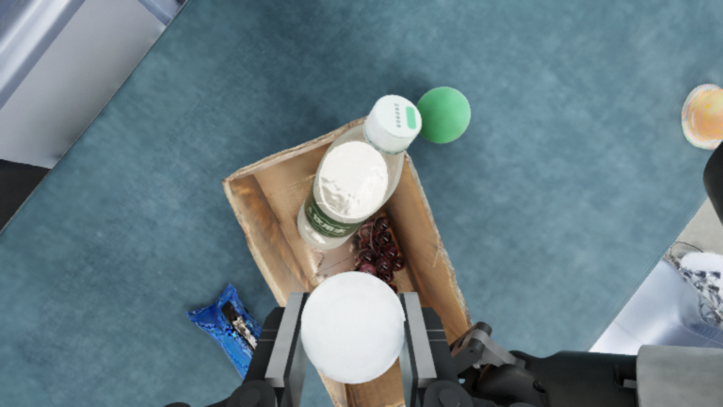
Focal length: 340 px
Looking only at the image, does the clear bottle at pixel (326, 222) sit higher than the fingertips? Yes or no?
yes

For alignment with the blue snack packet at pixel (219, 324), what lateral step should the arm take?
159 millimetres to the left

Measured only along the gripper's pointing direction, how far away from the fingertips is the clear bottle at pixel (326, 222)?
about 178 millimetres

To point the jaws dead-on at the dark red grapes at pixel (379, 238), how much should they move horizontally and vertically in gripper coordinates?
25 millimetres to the right, then 121 millimetres down

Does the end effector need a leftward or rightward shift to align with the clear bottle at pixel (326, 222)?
left

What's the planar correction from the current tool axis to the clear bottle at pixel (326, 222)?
29 millimetres to the left, then 59 millimetres down

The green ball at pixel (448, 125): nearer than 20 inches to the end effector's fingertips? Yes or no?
yes

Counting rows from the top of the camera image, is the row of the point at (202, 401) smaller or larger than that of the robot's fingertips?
larger

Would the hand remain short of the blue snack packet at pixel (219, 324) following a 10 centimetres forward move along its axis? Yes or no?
yes

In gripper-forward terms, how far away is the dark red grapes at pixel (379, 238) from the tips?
about 250 millimetres

